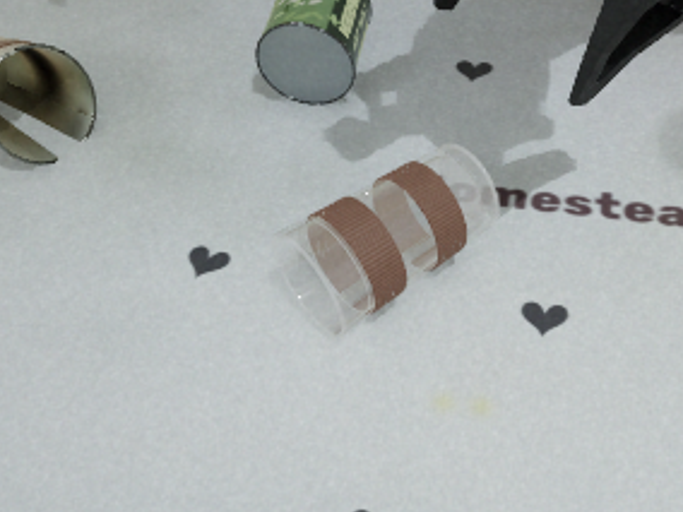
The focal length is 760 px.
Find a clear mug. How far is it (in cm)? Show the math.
Location: (390, 227)
Edges: (293, 293), (492, 181)
Apparent span = √((492 - 293)² + (293 - 181)²) = 228 px
True span ≈ 14.3 cm
Depth = focal length × true span / apparent span = 760 × 14.3 / 228 = 47.7 cm
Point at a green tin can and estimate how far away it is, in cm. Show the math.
Location: (321, 51)
Edges: (269, 18), (362, 49)
Apparent span = √((362 - 269)² + (49 - 18)²) = 98 px
True span ≈ 7.0 cm
Depth = focal length × true span / apparent span = 760 × 7.0 / 98 = 54.3 cm
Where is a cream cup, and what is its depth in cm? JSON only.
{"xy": [56, 80], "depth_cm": 58.3}
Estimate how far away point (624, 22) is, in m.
0.337
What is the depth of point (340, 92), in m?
0.584
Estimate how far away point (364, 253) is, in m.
0.431
